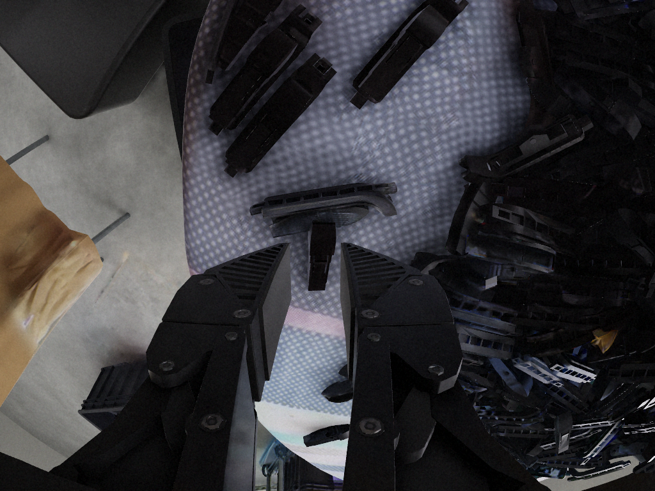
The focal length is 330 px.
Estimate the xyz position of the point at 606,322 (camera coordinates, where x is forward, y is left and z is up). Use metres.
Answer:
(0.153, -0.175, -0.048)

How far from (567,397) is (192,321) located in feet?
0.998

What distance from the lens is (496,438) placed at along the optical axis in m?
0.289

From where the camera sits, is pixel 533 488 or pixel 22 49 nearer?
pixel 533 488

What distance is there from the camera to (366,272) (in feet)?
0.367

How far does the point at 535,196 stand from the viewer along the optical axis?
149 millimetres

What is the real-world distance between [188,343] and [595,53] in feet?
0.683

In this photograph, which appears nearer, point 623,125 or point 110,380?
point 623,125

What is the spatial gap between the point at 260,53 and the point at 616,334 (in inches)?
9.74

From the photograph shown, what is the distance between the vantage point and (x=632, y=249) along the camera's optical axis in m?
0.121

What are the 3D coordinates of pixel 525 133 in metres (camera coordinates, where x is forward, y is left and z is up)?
(0.138, -0.098, 0.055)

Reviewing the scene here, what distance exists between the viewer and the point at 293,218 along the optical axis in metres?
0.172

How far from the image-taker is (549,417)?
241 mm

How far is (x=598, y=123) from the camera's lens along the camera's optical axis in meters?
0.141

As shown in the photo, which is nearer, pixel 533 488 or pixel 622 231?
pixel 533 488

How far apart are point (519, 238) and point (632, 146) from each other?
0.085 meters

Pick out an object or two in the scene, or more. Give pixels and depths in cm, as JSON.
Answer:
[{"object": "black plastic component", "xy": [497, 168], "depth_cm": 15.8}, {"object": "dark plastic strip", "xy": [334, 194], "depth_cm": 17.3}]

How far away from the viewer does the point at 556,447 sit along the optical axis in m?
0.217
